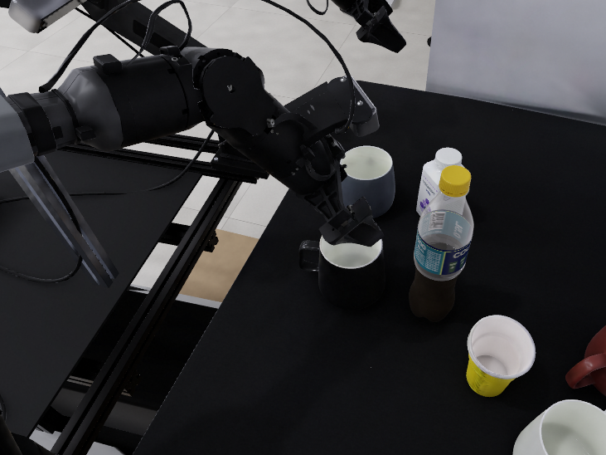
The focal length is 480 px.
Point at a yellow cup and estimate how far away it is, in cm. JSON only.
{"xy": [499, 344], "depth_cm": 58.3}
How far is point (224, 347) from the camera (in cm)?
62.6
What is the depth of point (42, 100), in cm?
30.2
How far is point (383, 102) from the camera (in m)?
0.987
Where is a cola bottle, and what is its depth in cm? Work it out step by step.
Position in the image: (435, 229)
Opposite edges: (416, 236), (469, 249)
Size in the image = sqrt((469 - 416)^2 + (249 - 236)^2) = 55 px
Physical size ≈ 6.2 cm
Depth = focal length * physical size / size in the image = 480 * 6.2 / 55 = 54.1 cm
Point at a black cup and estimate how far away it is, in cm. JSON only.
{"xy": [348, 270], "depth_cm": 59.8}
